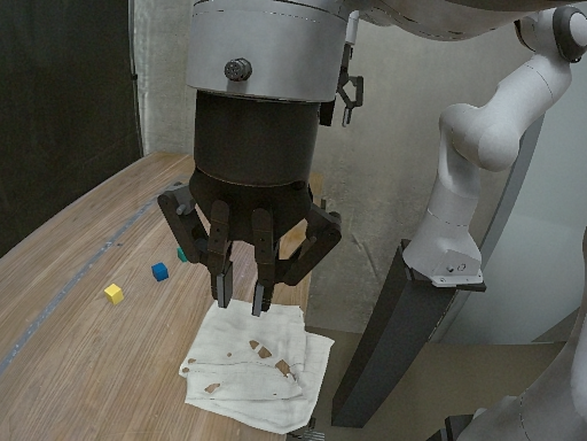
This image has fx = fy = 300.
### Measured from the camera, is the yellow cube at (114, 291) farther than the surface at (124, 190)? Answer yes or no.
No

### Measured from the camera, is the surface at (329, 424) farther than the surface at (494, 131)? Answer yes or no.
Yes

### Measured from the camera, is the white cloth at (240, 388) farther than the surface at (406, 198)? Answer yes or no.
No

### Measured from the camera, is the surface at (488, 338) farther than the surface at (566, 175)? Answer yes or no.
Yes

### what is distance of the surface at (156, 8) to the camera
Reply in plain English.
Looks like 35.4 inches.

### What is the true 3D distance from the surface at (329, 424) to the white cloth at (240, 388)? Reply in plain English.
38.6 inches or so.

